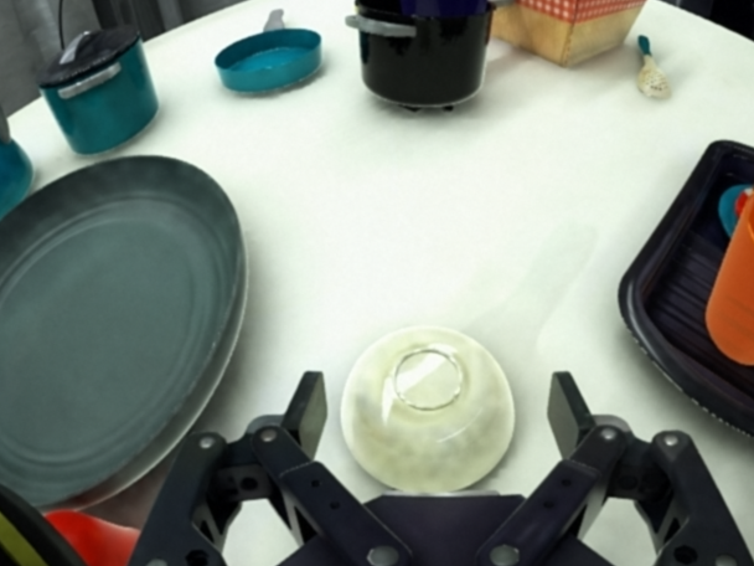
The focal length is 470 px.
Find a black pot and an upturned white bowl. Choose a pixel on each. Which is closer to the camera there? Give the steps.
Black pot: at (396, 70), depth ~ 34.3 cm
Upturned white bowl: at (394, 392), depth ~ 18.1 cm
Comparison: 18.1 < 34.3
Closer to the camera: upturned white bowl
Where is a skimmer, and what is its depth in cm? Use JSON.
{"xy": [651, 70], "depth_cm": 43.8}
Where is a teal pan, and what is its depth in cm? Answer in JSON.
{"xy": [263, 52], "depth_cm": 47.9}
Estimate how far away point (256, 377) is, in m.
0.222
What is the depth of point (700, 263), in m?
0.269
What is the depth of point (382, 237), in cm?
28.8
